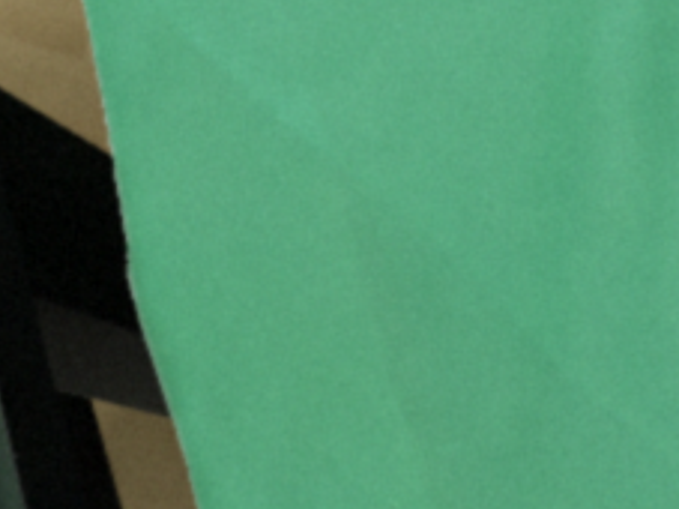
[request] Camera-to-pixel (432, 324) range? Report lengths in mm.
[reply] Looks like 238 mm.
[request] In terms of distance to the camera, which is greater: pixel (154, 49) or pixel (414, 360)?
[reply] Pixel (154, 49), by depth.
[request] what depth is pixel (169, 372) at
Report lengths in mm.
[reply] 251 mm, roughly.
[request] What's the camera depth reading for pixel (46, 441)? Report lengths in mm.
[reply] The camera is 287 mm from pixel (46, 441).
[request] what is distance between pixel (46, 441) and pixel (414, 360)
Report lengths in mm.
[reply] I get 93 mm.
[request] Are the camera and pixel (671, 58) separated by more than 170 mm? Return a boolean.
[reply] True
[request] I need to know if pixel (291, 390) is closer than 590 mm to the camera. Return a boolean.
[reply] True
